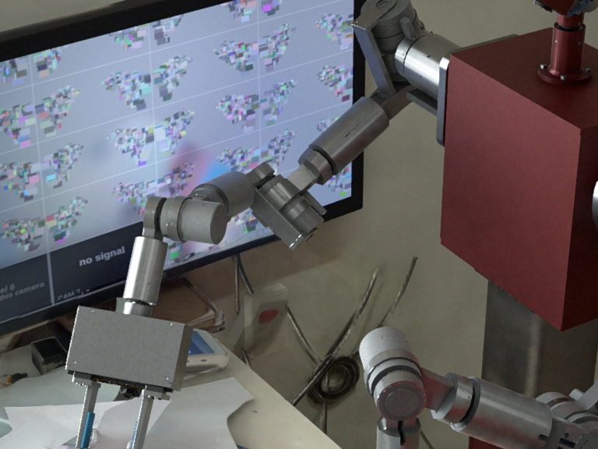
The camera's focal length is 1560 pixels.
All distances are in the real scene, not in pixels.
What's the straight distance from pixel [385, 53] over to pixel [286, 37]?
19 cm.
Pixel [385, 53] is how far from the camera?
227 cm.
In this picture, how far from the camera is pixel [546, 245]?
197 cm.
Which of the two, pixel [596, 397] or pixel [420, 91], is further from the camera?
Pixel [420, 91].
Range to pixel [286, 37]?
239 cm.
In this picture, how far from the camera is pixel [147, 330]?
198 cm.
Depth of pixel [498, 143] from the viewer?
200 cm.
